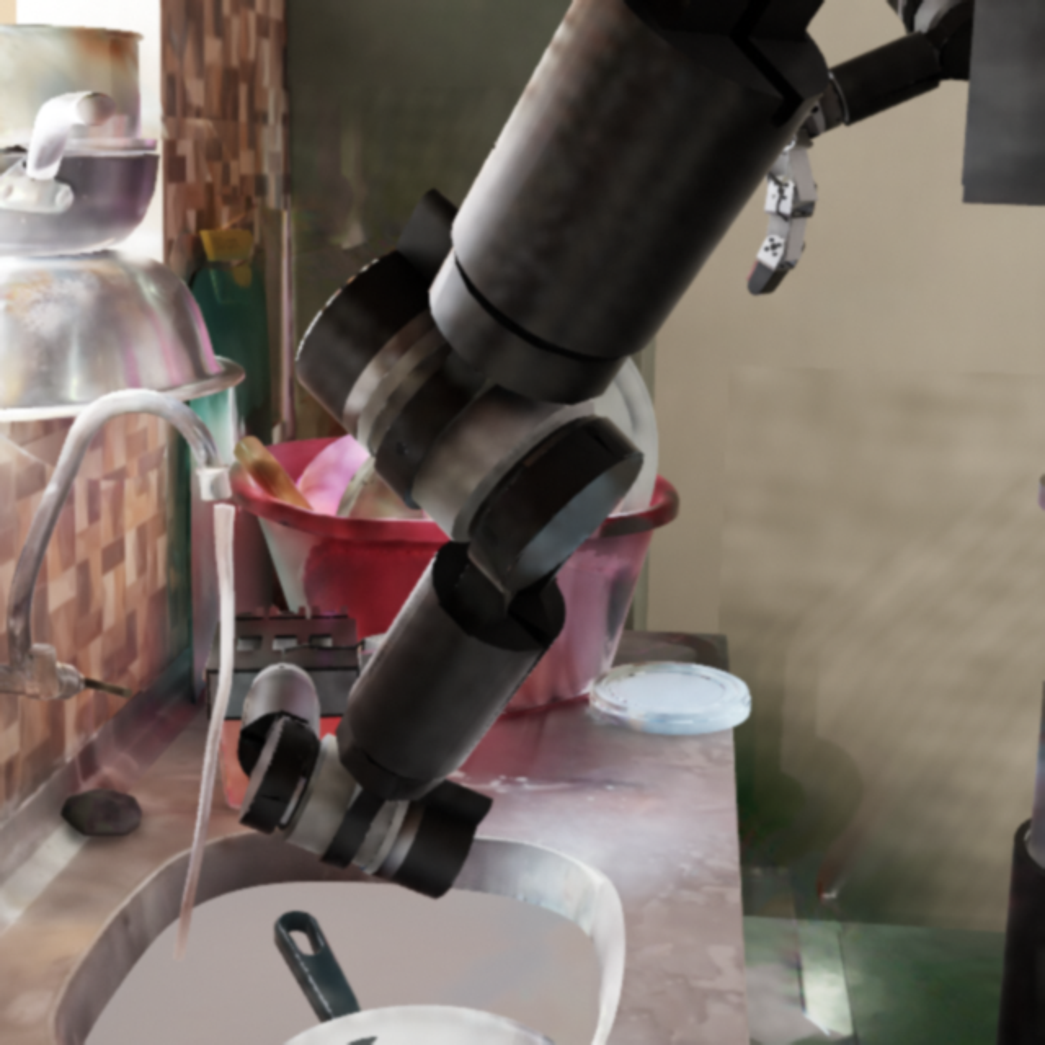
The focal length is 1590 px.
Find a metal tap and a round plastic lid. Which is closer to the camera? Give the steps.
Metal tap: pixel (66, 681), depth: about 109.4 cm
Round plastic lid: pixel (665, 691), depth: about 154.3 cm
Compare the depths: 109.4 < 154.3
Closer to the camera: metal tap
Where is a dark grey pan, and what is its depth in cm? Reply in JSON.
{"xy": [93, 200], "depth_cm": 120.0}
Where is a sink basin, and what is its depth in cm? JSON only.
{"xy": [489, 853], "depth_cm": 124.5}
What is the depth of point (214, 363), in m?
1.27
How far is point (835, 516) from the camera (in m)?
2.85
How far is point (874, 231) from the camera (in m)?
2.73
